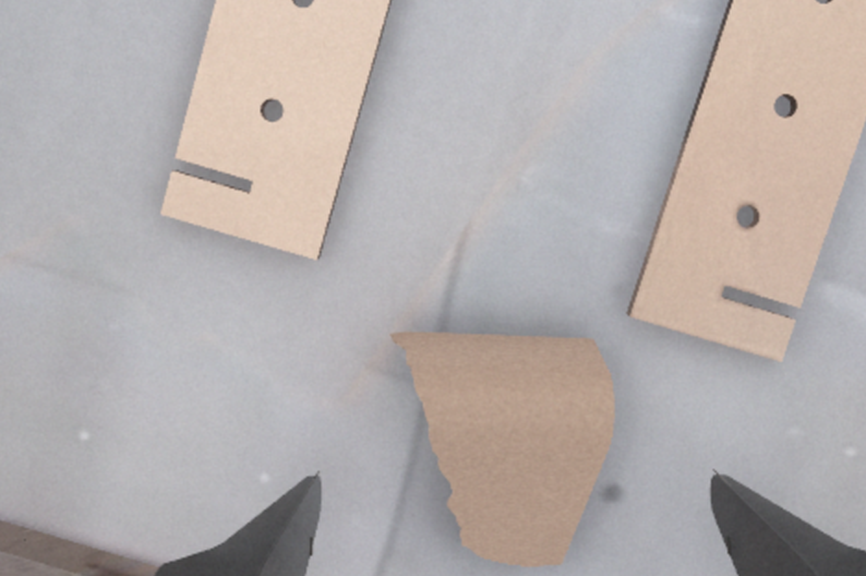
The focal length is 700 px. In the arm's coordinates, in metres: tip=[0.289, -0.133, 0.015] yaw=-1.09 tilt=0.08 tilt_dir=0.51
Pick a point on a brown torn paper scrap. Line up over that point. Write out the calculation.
Brown torn paper scrap: at (510, 508)
Going straight down, the gripper lands at: (507, 456)
Error right in the image ≈ 0.001 m
Error up in the image ≈ -0.015 m
Image right, in the arm's axes = (cos(yaw), sin(yaw)) = (cos(-1.09), sin(-1.09)) = (0.462, -0.887)
Image up, in the arm's axes = (-sin(yaw), cos(yaw)) = (0.887, 0.462)
Move = error right × image right + error up × image up = 0.001 × (0.462, -0.887) + (-0.015) × (0.887, 0.462) = (-0.013, -0.008) m
Goal = tip + move = (0.289, -0.133) + (-0.013, -0.008) = (0.276, -0.141) m
Distance to move = √((-0.013)² + (-0.008)²) = 0.015 m
Lined up before moving (within 0.02 m)? 0.015 < 0.02, so yes
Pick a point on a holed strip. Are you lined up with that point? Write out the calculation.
Holed strip: at (807, 63)
Going straight down, the gripper lands at: (507, 456)
Error right in the image ≈ 0.063 m
Error up in the image ≈ 0.075 m
Image right, in the arm's axes = (cos(yaw), sin(yaw)) = (cos(-1.09), sin(-1.09)) = (0.462, -0.887)
Image up, in the arm's axes = (-sin(yaw), cos(yaw)) = (0.887, 0.462)
Move = error right × image right + error up × image up = 0.063 × (0.462, -0.887) + 0.075 × (0.887, 0.462) = (0.096, -0.021) m
Goal = tip + move = (0.289, -0.133) + (0.096, -0.021) = (0.385, -0.154) m
Distance to move = √(0.096² + (-0.021)²) = 0.098 m
Lined up (within 0.02 m)? 0.098 ≥ 0.02, so no
